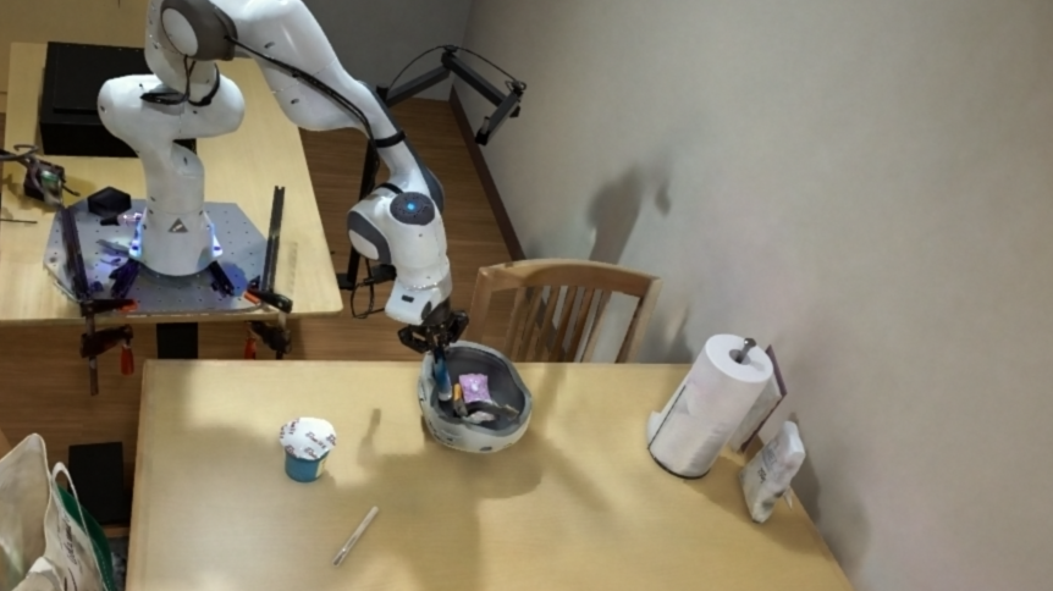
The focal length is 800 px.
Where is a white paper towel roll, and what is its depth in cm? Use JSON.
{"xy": [716, 401], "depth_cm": 149.3}
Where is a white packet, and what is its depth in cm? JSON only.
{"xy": [781, 457], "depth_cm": 151.4}
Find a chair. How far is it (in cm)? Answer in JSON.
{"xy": [610, 276], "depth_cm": 196.5}
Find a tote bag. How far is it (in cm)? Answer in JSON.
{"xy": [66, 567], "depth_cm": 125.2}
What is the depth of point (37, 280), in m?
1.618
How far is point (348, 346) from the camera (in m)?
2.872
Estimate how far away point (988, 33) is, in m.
1.334
